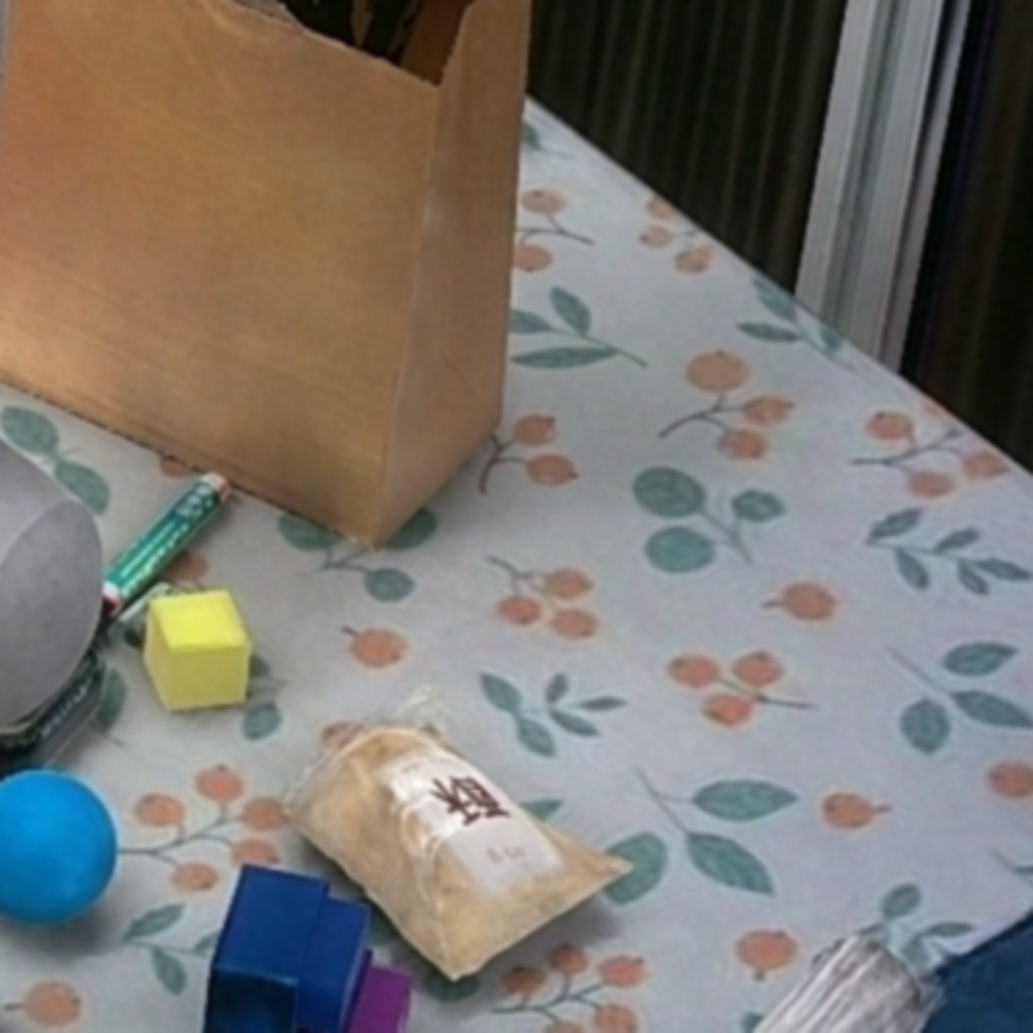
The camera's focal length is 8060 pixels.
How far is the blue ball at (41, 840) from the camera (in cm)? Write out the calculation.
True span ~ 6.2 cm
Edges: (41, 771), (41, 925)
Apparent span = 925 - 771 = 154 px
Depth = focal length * true span / apparent span = 8060 * 6.2 / 154 = 324.5 cm
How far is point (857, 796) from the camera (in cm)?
339.3
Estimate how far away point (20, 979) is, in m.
3.265
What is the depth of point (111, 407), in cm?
354.2
